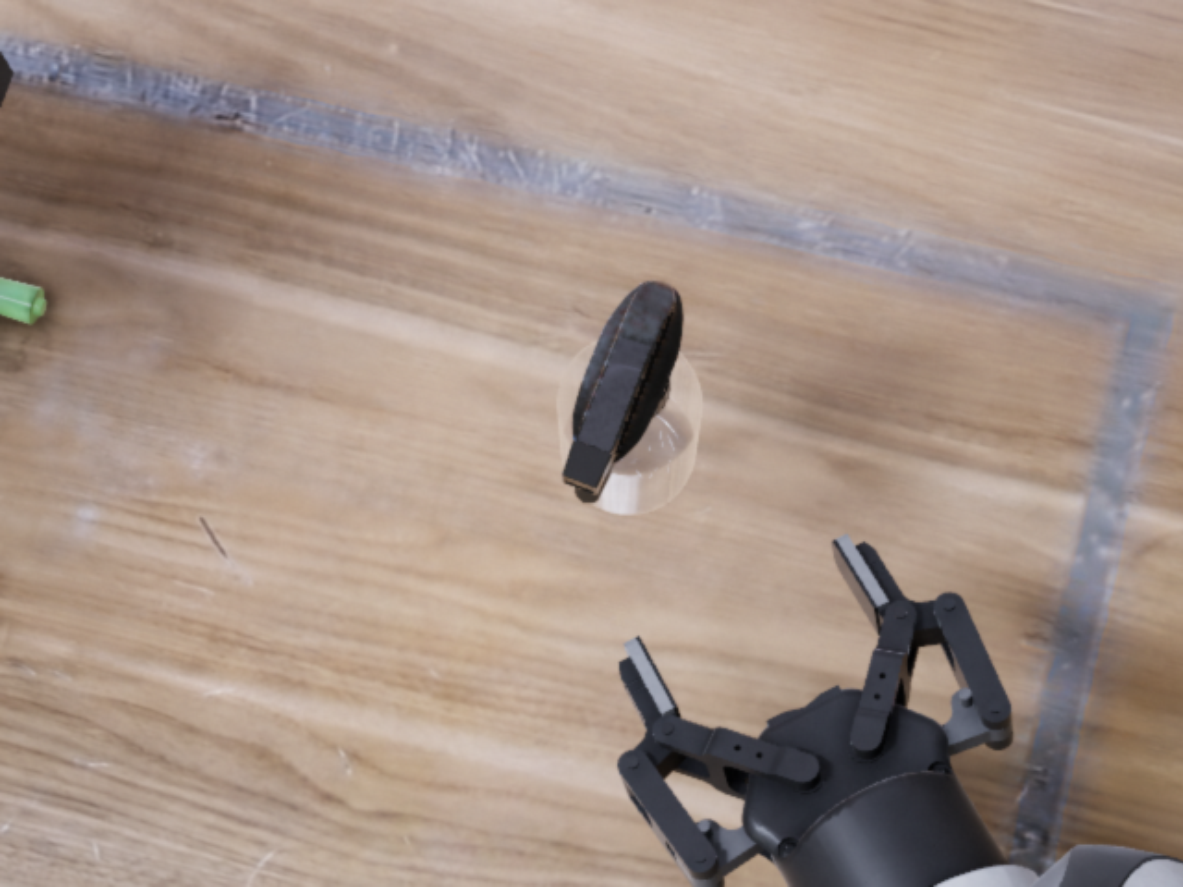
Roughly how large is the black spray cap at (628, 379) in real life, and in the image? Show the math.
Physical size: about 9.4 cm
Opposite edges: (580, 500), (667, 282)
Apparent size = sqrt((667 - 580)^2 + (500 - 282)^2) = 235 px
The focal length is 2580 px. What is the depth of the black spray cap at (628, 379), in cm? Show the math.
Depth = focal length * physical size / apparent size = 2580 * 9.4 / 235 = 103.2 cm
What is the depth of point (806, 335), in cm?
116.8
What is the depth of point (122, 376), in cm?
115.2
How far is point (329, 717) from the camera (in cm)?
112.1
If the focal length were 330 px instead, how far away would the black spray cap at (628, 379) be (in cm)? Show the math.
Depth = focal length * physical size / apparent size = 330 * 9.4 / 235 = 13.2 cm
